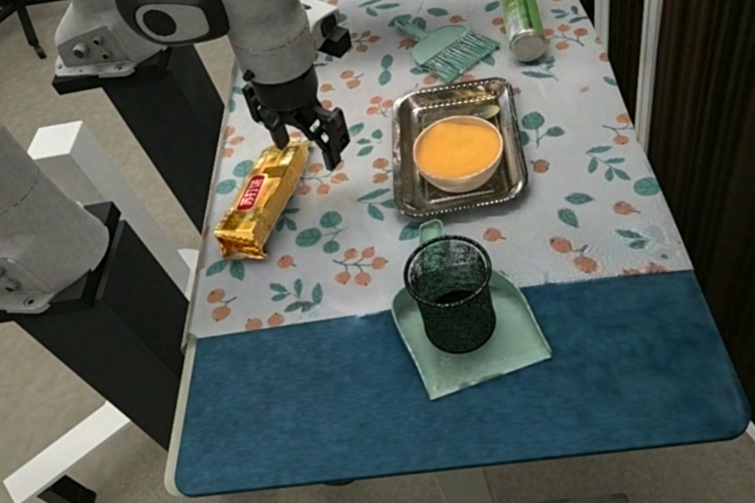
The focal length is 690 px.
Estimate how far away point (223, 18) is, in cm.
67.8
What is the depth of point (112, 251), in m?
0.973
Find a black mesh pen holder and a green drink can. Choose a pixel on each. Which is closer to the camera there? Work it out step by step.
Black mesh pen holder: pixel (467, 333), depth ≈ 73.9 cm
Green drink can: pixel (529, 22), depth ≈ 104.8 cm
Compare the depths: 73.9 < 104.8
Closer to the camera: black mesh pen holder
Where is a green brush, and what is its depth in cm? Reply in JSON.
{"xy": [439, 47], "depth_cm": 112.2}
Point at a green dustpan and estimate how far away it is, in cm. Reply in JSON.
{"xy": [506, 351], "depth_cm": 75.6}
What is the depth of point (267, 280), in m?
0.884
